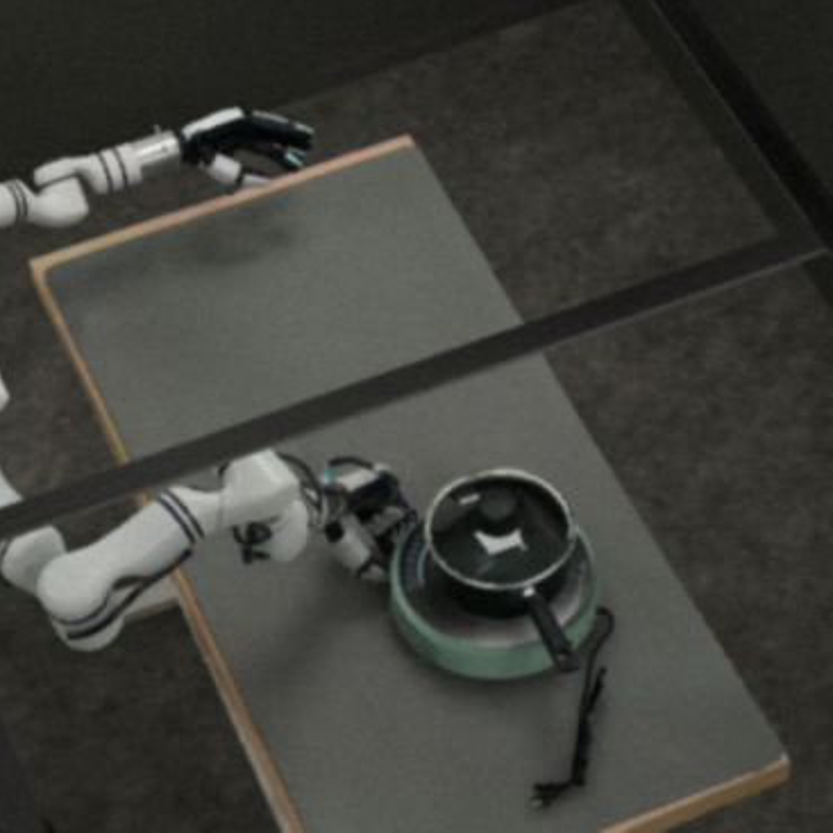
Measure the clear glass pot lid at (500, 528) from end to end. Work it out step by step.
Physical size ≈ 19.2 cm
Edge pixels: (424, 528), (573, 528)
Size in the image = 573 - 424 = 149 px
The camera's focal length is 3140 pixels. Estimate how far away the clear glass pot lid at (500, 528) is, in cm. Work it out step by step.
Distance = focal length * physical size / size in the image = 3140 * 19.2 / 149 = 404.6 cm
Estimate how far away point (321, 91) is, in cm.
587.0
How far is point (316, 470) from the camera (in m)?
4.328
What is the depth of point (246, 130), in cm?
447.2
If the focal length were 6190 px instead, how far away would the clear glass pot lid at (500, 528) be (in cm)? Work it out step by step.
Distance = focal length * physical size / size in the image = 6190 * 19.2 / 149 = 797.6 cm
